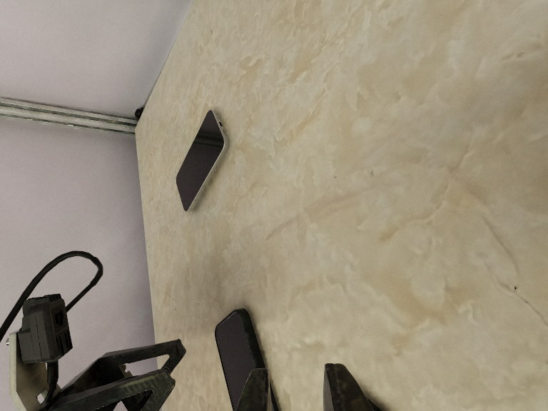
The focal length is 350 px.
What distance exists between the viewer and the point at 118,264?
28.07 inches

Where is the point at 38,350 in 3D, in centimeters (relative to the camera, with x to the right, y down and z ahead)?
(-18.5, 11.4, 27.3)

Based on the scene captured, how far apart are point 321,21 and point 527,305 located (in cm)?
26.3

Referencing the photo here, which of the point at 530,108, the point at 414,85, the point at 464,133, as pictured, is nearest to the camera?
the point at 530,108

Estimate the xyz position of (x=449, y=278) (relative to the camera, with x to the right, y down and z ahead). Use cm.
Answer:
(10.5, 4.4, 21.0)

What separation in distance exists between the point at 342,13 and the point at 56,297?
13.30 inches

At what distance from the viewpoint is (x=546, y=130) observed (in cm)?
17.2

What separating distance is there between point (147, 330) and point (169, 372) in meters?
0.477

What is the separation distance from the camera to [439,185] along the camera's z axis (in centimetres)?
21.6

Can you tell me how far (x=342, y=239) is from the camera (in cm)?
27.9

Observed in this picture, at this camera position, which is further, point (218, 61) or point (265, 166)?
point (218, 61)

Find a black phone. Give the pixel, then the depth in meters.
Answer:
(203,168), 0.470 meters

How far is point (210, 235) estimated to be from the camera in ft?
1.545

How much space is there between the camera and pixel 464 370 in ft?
0.660

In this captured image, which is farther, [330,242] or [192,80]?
[192,80]

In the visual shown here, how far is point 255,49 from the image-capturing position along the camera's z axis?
391 millimetres

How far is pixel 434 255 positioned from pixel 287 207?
0.494 ft

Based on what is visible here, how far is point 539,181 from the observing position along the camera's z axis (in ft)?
0.572
